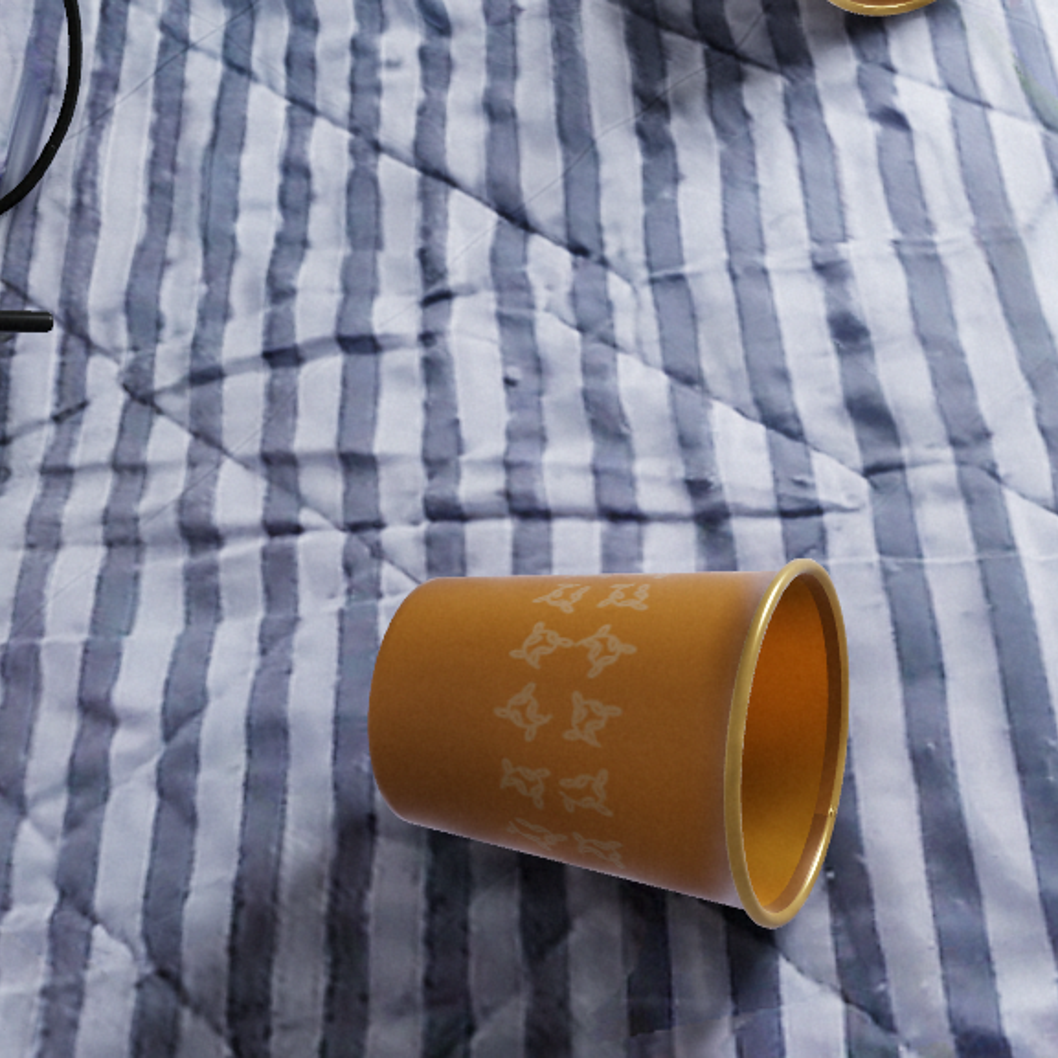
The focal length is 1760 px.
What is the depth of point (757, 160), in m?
0.48
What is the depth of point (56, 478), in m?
0.47
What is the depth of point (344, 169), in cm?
50.9
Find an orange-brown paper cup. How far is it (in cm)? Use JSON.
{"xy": [546, 684], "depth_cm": 33.2}
